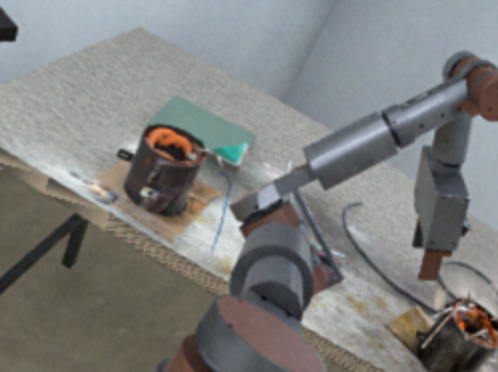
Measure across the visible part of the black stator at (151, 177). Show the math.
Real size ≈ 17.2 cm
Edge pixels: (129, 200), (194, 135)
Apparent size = √((194 - 129)² + (200 - 135)²) = 92 px
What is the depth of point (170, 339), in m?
2.195
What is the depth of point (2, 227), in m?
2.235
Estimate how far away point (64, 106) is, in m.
1.245
